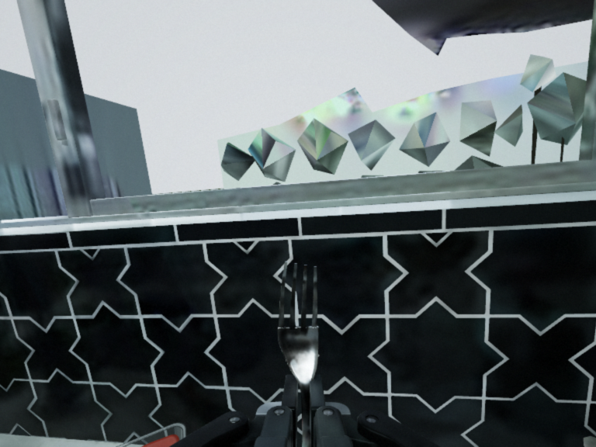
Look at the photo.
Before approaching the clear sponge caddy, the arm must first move 168 mm left and 151 mm down.
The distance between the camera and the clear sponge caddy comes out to 369 mm.
